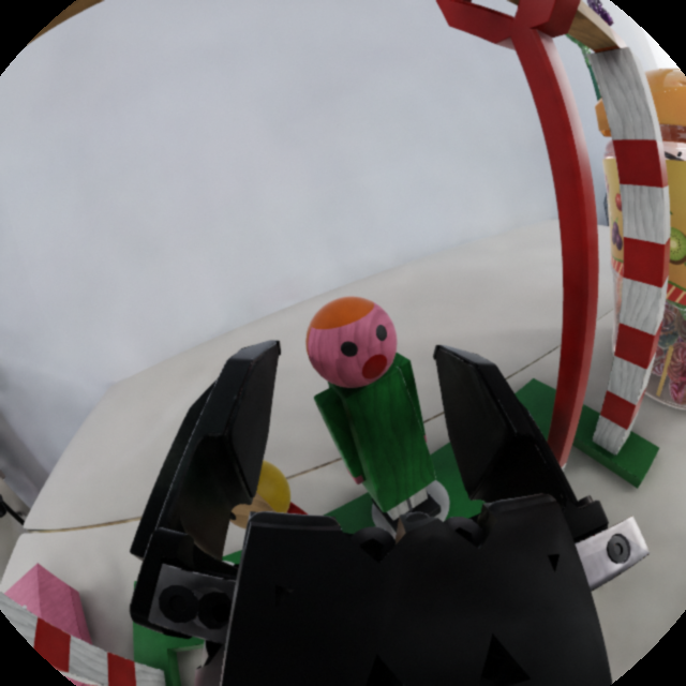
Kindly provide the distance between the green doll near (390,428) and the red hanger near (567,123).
It's about 106 millimeters.
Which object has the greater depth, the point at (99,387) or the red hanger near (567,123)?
The point at (99,387) is the farther one.
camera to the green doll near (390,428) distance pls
Its depth is about 106 millimeters.
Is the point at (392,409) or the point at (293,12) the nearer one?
Should be the point at (392,409).
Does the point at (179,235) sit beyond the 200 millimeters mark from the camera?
Yes
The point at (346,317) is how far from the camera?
I'd estimate 88 millimeters.
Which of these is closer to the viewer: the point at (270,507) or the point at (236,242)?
The point at (270,507) is the nearer one.
